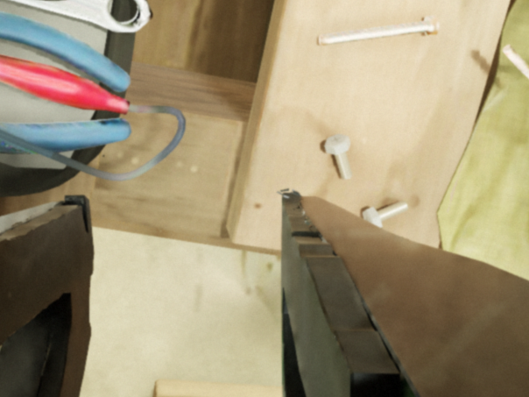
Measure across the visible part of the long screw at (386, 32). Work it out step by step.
True span ≈ 5.0 cm
Edge pixels: (319, 44), (439, 24)
Span in the image = sqrt((439 - 319)^2 + (44 - 24)^2) = 122 px
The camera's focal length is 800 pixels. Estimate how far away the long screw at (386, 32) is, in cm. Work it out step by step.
Distance = focal length * true span / span in the image = 800 * 5.0 / 122 = 32.8 cm
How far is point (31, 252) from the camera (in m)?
0.08
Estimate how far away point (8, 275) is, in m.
0.07
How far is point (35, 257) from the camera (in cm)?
8.0
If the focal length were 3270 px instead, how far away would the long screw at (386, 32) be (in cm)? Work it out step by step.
Distance = focal length * true span / span in the image = 3270 * 5.0 / 122 = 134.0 cm
